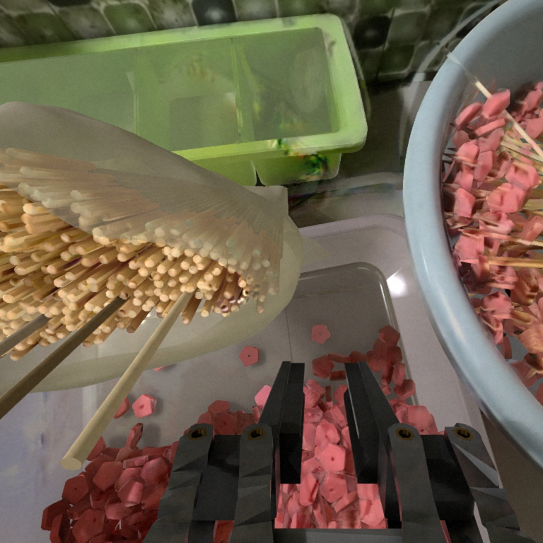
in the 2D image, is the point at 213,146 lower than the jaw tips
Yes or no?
No

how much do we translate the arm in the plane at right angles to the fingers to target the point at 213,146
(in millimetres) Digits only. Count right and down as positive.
[-74, -136]

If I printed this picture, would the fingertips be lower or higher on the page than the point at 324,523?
Higher

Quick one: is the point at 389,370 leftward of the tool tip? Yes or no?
No

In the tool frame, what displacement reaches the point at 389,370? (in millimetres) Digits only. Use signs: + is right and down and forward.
[51, 24, 58]

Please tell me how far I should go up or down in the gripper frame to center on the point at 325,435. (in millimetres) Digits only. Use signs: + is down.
54

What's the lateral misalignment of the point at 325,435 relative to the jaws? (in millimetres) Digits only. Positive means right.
2

